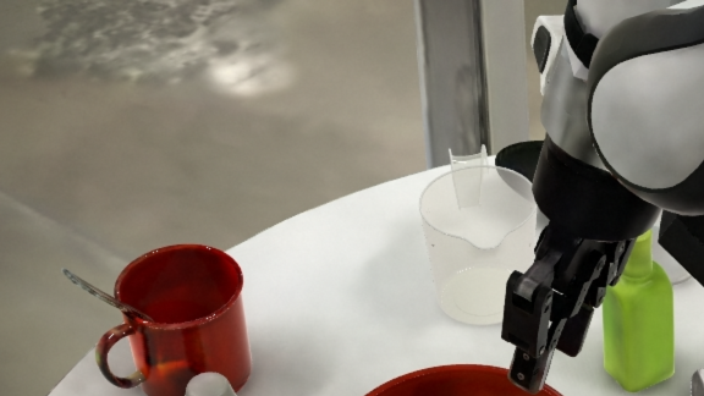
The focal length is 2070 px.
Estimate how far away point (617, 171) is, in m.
0.996
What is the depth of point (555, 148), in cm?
114.5
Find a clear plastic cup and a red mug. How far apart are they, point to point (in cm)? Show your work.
Clear plastic cup: at (482, 249), depth: about 138.7 cm
Red mug: at (181, 296), depth: about 144.2 cm
Offset in the image plane: about 21.1 cm
Depth offset = 144.2 - 138.7 = 5.5 cm
Total distance = sqrt(offset in the image plane^2 + depth offset^2) = sqrt(21.1^2 + 5.5^2) = 21.8 cm
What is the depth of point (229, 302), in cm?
136.6
